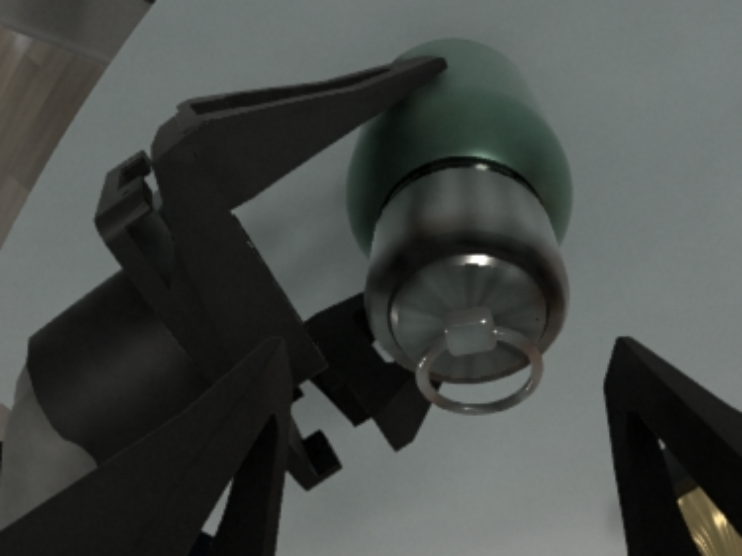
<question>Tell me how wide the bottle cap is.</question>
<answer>4.2 cm</answer>
